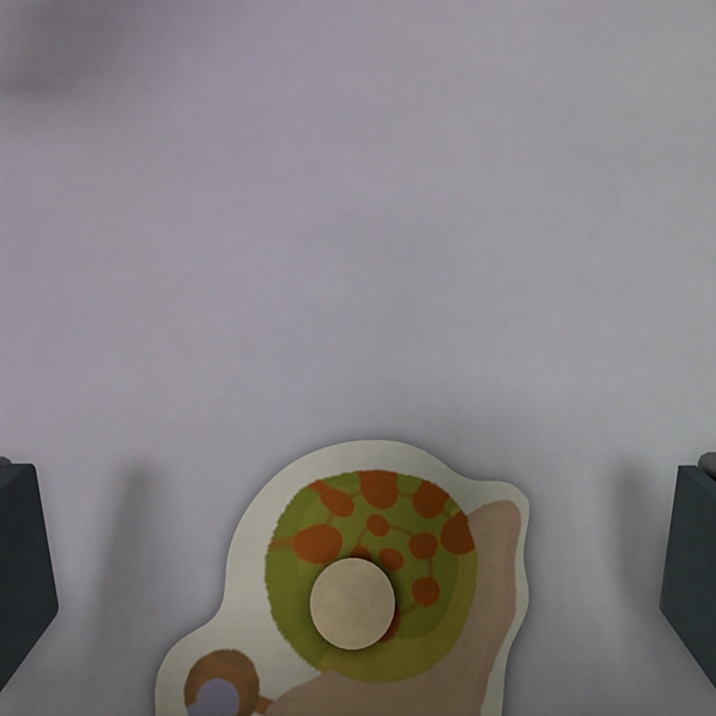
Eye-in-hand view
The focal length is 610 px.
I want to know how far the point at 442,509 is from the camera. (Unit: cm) Roughly 10.2 cm from the viewpoint.
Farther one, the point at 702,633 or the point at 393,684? My answer is the point at 393,684.
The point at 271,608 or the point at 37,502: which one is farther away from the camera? That would be the point at 271,608.
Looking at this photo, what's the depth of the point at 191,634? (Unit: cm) 9.4 cm or so.
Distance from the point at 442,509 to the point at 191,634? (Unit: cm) Close to 4.4 cm.
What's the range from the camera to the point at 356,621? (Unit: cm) Somewhere near 8.3 cm.
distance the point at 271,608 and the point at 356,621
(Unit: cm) About 1.9 cm apart.
